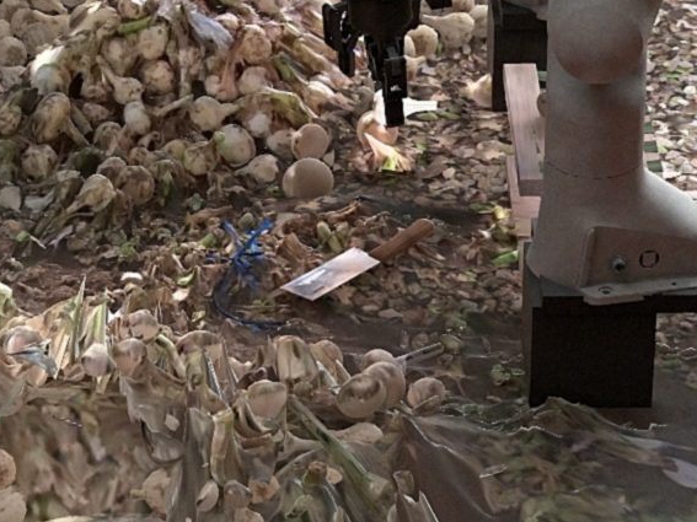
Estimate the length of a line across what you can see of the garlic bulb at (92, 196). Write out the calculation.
Actual size ≈ 5.9 cm
Edge pixels: (79, 214), (106, 178)
Apparent size = √((106 − 79)² + (214 − 178)²) = 45 px
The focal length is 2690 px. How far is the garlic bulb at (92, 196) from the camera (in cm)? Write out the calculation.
Distance = focal length × actual size ÷ apparent size = 2690 × 5.9 ÷ 45 = 352.7 cm
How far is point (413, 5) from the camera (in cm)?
343.6
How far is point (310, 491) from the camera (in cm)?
287.8
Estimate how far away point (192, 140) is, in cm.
357.3
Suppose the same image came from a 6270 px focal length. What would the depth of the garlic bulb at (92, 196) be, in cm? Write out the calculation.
Distance = focal length × actual size ÷ apparent size = 6270 × 5.9 ÷ 45 = 822.1 cm
